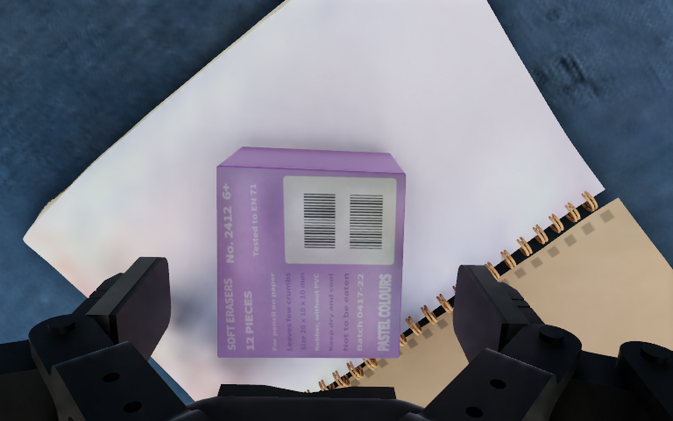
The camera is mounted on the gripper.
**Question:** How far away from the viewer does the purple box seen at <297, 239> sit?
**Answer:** 0.163 m

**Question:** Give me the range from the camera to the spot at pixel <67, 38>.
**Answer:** 0.201 m

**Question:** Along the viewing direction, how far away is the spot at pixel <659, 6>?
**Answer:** 0.202 m

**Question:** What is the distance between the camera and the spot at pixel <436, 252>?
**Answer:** 0.215 m

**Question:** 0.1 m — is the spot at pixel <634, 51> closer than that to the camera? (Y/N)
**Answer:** N

